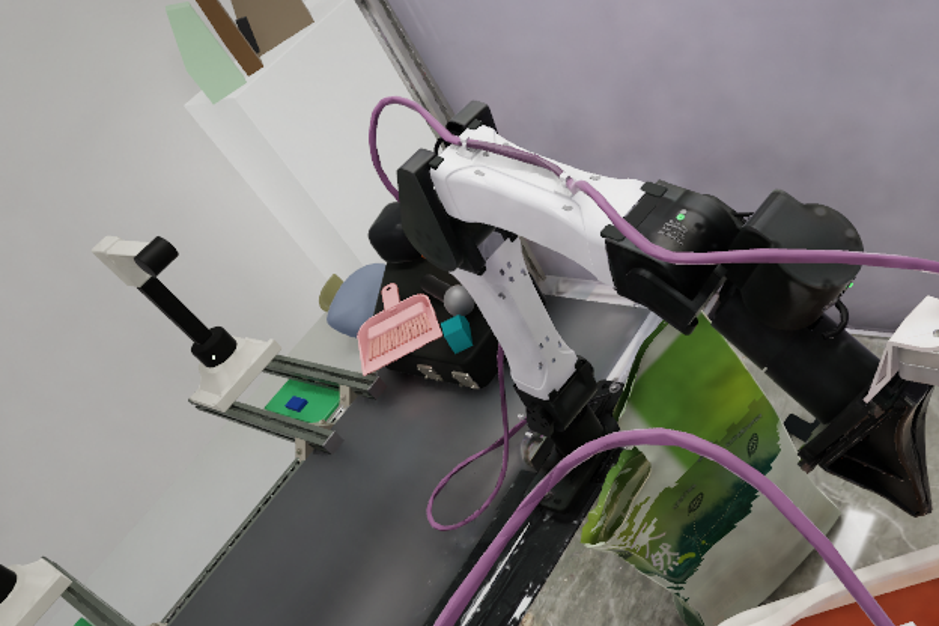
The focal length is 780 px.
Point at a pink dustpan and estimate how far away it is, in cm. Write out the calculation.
Location: (393, 295)
Edges: (358, 339), (430, 303)
Size in pixels = sqrt((430 - 358)^2 + (339 - 303)^2) = 80 px
Physical size ≈ 12.9 cm
Distance from the camera = focal length * physical size / size in pixels = 780 * 12.9 / 80 = 125.8 cm
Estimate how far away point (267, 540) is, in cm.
116.0
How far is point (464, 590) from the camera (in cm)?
38.4
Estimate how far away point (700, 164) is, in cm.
92.7
